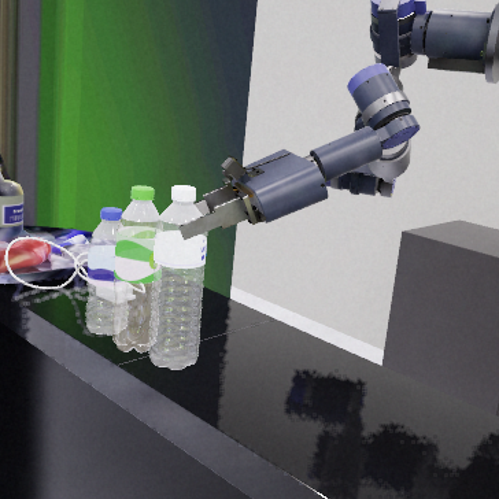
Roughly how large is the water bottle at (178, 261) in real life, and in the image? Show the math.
Actual span ≈ 21.7 cm
Endpoints: (170, 368), (183, 201)
Apparent span = √((183 - 170)² + (368 - 201)²) = 168 px
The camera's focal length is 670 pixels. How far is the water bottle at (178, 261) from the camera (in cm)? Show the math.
Distance from the camera = focal length × actual span / apparent span = 670 × 21.7 / 168 = 86.5 cm
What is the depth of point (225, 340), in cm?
101.0
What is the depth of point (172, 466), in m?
0.858
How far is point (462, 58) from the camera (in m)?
1.368
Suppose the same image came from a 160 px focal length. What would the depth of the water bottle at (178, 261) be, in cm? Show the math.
Distance from the camera = focal length × actual span / apparent span = 160 × 21.7 / 168 = 20.7 cm
